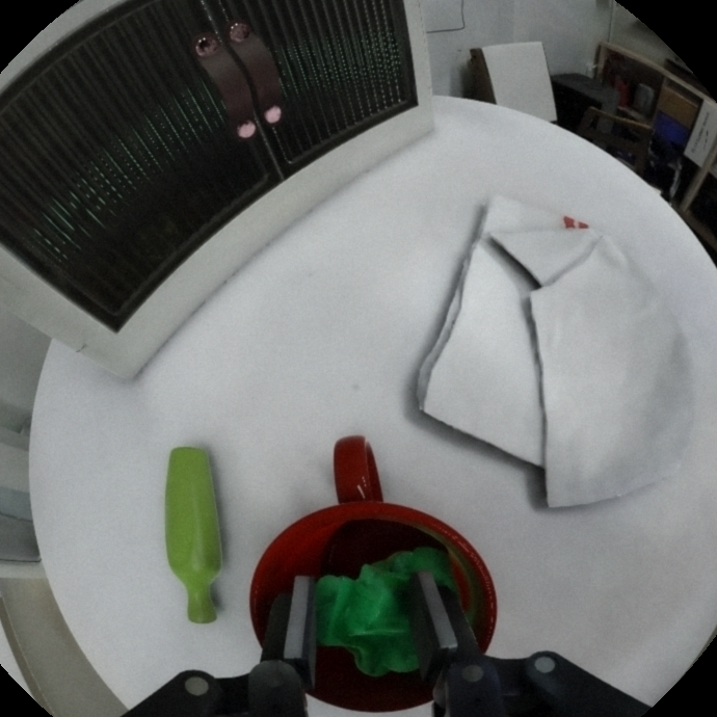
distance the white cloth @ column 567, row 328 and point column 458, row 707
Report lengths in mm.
about 204 mm
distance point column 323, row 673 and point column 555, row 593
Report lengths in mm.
about 145 mm
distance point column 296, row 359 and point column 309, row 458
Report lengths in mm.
about 72 mm
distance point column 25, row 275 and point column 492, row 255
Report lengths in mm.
about 332 mm
